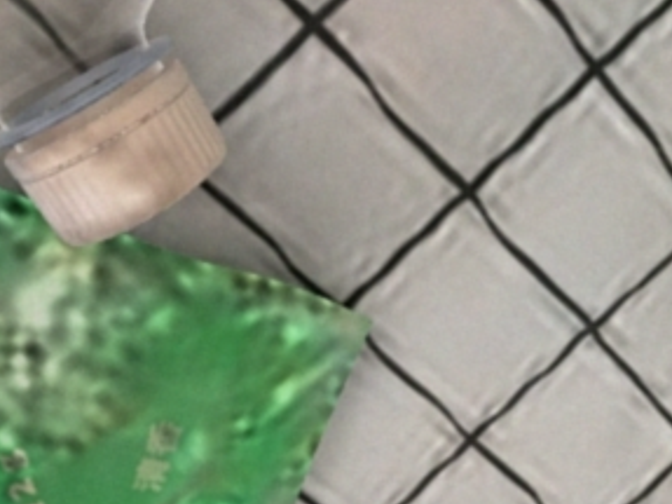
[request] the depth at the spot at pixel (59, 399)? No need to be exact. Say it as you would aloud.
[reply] Twenty centimetres
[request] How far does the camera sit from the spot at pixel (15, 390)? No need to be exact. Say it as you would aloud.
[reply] Nineteen centimetres
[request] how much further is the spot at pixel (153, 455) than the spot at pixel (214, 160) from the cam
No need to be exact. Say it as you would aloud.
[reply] Five centimetres
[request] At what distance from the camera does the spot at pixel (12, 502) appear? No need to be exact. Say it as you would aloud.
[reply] Twenty centimetres
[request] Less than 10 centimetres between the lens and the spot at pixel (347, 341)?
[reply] No
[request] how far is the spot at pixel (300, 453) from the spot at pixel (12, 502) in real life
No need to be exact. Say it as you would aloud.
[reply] Six centimetres
